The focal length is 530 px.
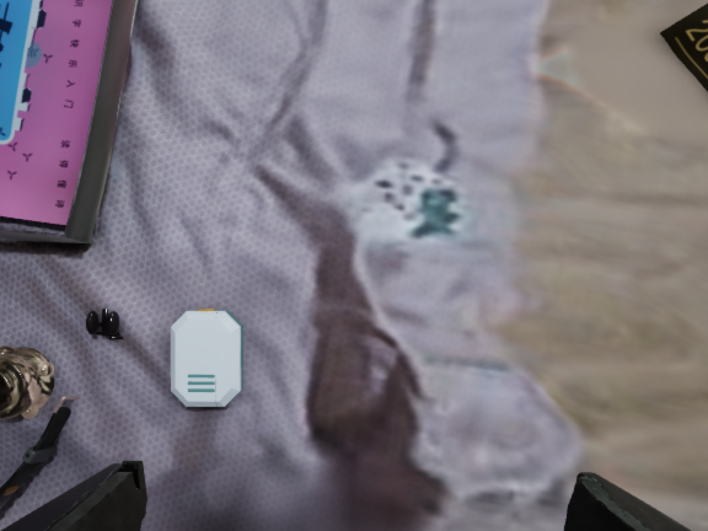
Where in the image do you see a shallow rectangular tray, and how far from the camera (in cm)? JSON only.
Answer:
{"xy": [102, 113], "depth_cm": 32.8}

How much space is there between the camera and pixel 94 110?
1.039 ft

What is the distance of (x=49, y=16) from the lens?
0.349 meters

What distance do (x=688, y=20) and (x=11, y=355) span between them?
1.560ft

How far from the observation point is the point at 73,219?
1.037 ft

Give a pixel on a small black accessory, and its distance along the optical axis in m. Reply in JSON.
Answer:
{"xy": [108, 326], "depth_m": 0.330}

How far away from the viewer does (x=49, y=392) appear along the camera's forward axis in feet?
1.129

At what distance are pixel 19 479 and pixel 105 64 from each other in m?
0.271

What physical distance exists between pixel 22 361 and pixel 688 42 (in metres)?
0.468

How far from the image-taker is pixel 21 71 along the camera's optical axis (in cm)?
34.8

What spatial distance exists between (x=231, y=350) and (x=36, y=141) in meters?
0.194

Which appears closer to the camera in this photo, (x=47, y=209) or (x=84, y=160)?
(x=84, y=160)

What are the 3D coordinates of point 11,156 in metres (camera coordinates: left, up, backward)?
(0.231, 0.073, -0.344)

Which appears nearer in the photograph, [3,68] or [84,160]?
[84,160]

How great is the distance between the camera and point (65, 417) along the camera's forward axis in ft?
1.117

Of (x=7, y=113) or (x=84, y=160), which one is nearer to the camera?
(x=84, y=160)

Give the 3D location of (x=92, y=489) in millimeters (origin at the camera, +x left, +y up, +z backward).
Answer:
(39, -34, -78)

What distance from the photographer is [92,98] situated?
345mm

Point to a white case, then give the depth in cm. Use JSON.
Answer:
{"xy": [197, 360], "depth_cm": 33.0}

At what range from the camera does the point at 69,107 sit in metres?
0.346

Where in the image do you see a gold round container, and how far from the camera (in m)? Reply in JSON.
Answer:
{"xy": [12, 375], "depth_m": 0.320}
